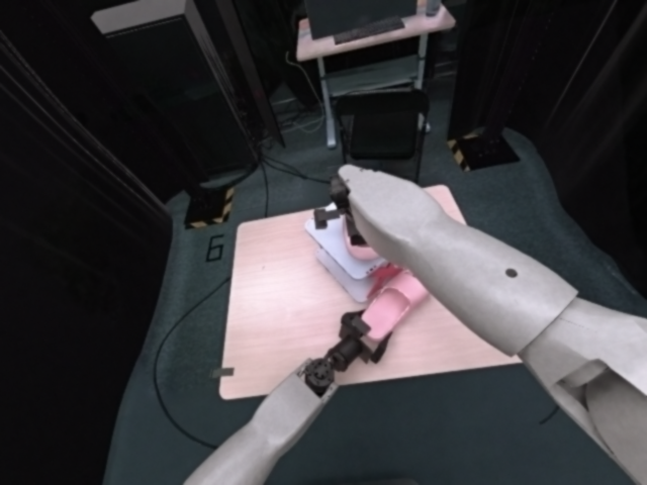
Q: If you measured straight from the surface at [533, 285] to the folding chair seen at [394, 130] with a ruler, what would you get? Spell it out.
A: One hundred thirty-three centimetres
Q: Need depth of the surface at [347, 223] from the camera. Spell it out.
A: Fifty-eight centimetres
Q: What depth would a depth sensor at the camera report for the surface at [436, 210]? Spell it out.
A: Thirty-five centimetres
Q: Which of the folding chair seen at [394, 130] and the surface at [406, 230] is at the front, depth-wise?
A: The surface at [406, 230]
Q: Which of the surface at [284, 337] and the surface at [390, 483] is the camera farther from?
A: The surface at [390, 483]
